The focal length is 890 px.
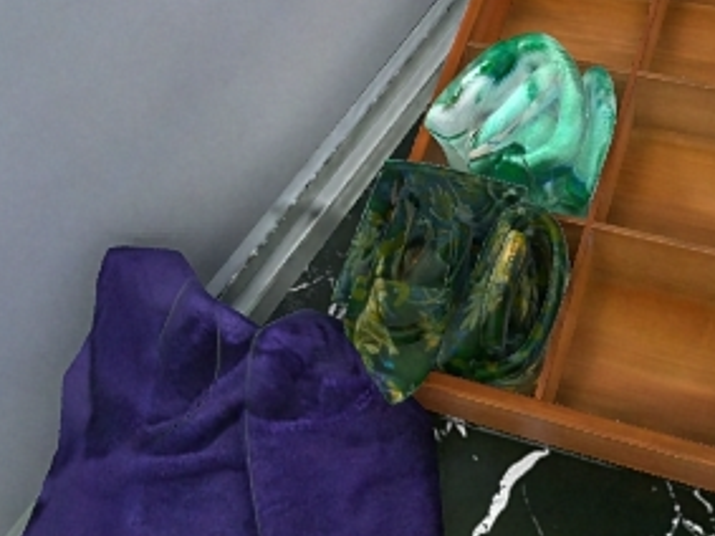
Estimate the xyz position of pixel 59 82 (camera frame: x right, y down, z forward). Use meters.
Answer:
(-0.119, -0.075, 0.377)

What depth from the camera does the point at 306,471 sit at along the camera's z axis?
38.2cm

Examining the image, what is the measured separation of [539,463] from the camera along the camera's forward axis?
1.302 ft

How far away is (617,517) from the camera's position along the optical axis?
0.379 metres

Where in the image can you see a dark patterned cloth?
(408,299)

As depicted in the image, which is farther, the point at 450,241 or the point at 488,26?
the point at 488,26

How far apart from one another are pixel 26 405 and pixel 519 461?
24.2 cm

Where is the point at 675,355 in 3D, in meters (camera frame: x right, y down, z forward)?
(0.145, 0.040, 0.395)

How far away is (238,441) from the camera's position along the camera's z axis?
1.329 ft

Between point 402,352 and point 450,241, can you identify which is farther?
point 450,241

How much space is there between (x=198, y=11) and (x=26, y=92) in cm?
9.0

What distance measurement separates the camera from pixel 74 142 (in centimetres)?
39.9

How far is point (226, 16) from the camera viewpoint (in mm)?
434

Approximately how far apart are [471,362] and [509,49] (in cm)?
14.7

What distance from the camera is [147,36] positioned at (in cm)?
40.2

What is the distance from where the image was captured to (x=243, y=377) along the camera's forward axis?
1.273 ft

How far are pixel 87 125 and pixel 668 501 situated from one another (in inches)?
11.78

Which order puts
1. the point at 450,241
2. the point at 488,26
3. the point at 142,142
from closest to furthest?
1. the point at 450,241
2. the point at 142,142
3. the point at 488,26
